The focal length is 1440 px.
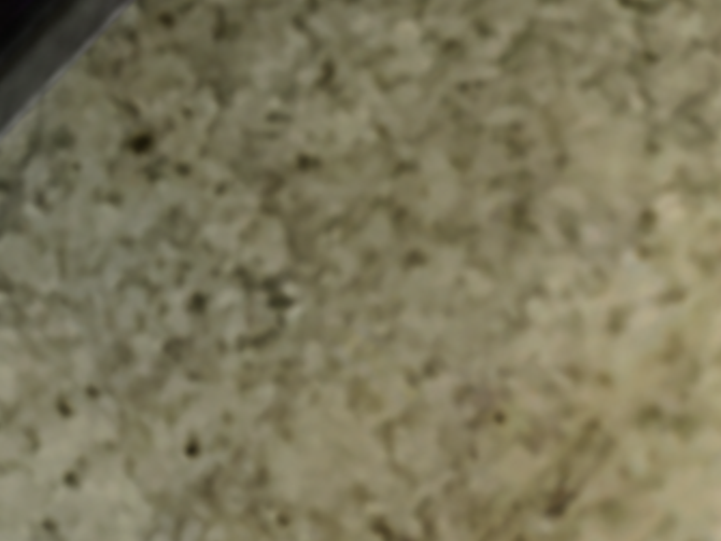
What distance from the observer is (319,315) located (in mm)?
597

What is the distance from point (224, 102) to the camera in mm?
618

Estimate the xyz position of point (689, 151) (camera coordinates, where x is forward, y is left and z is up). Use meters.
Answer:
(0.583, -0.134, 0.049)

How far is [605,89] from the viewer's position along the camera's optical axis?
593 mm

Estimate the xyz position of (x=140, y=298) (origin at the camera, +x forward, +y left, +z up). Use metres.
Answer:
(0.610, 0.090, -0.012)

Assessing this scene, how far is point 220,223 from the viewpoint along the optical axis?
0.610 metres

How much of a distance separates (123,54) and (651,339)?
25.2 cm

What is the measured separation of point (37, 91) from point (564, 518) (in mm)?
269

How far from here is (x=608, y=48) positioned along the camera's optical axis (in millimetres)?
596

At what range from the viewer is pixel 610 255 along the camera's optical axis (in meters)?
0.582

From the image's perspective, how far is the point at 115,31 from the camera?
2.070 feet

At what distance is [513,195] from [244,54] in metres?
0.129

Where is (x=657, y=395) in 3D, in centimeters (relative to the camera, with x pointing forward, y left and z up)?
(57.0, -11.9, -5.0)

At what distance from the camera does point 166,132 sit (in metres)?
0.620

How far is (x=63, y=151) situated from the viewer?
2.053 feet
